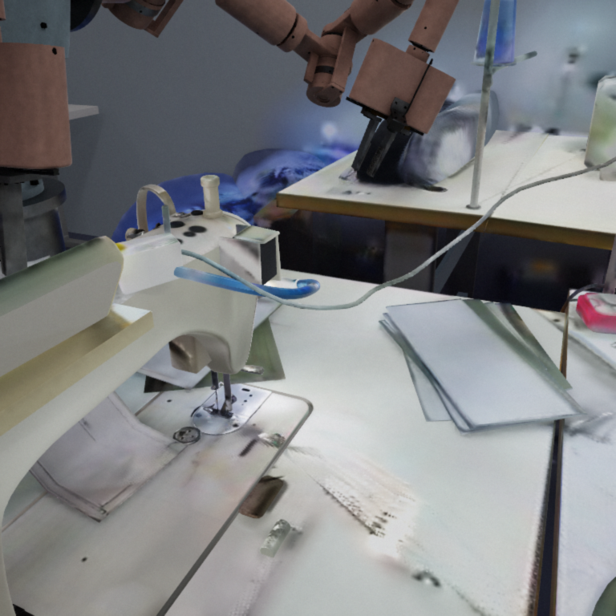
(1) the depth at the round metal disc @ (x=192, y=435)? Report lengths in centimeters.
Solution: The round metal disc @ (x=192, y=435) is at a depth of 64.6 centimetres.
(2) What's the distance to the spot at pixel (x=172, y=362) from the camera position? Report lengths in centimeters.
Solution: Along the camera's viewing axis, the spot at pixel (x=172, y=362) is 60.6 centimetres out.
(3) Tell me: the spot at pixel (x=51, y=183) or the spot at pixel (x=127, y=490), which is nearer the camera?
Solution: Between the spot at pixel (x=51, y=183) and the spot at pixel (x=127, y=490), the one that comes first in depth is the spot at pixel (x=127, y=490).
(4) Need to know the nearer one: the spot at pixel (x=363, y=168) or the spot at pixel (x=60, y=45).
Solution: Comparing the spot at pixel (x=363, y=168) with the spot at pixel (x=60, y=45), the nearer to the camera is the spot at pixel (x=60, y=45).
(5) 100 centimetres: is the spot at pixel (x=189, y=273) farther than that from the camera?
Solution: no
